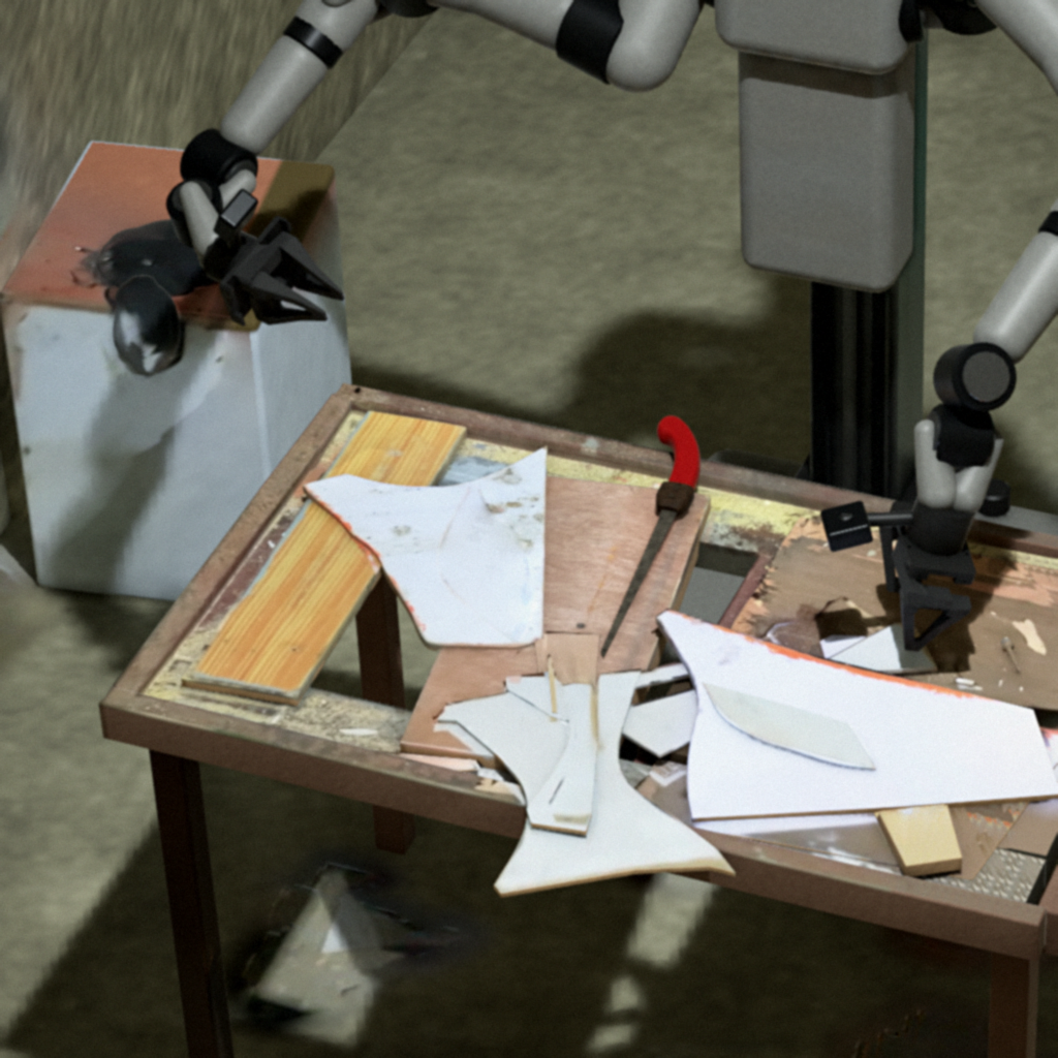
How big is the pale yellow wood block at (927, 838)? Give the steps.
Actual size ≈ 6.0 cm
Edges: (889, 844), (955, 834)
Apparent size = sqrt((955 - 889)^2 + (844 - 834)^2) = 67 px
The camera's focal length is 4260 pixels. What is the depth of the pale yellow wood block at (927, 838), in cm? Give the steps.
Distance = focal length * actual size / apparent size = 4260 * 6.0 / 67 = 381.5 cm
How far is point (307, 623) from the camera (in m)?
4.137
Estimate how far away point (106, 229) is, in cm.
499.2
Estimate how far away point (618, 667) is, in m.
4.059
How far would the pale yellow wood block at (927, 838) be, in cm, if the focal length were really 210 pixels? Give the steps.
Distance = focal length * actual size / apparent size = 210 * 6.0 / 67 = 18.8 cm
